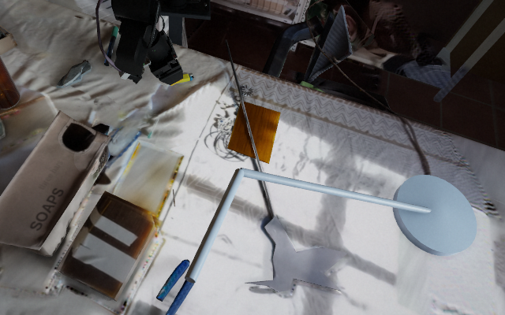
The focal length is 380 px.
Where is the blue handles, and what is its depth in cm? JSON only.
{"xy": [175, 275], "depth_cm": 71.6}
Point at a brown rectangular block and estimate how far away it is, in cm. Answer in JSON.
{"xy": [120, 226], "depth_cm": 74.2}
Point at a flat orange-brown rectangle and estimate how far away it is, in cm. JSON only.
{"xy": [267, 129], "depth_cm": 95.9}
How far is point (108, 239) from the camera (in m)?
0.726
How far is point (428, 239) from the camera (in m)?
0.849
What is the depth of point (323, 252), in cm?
80.7
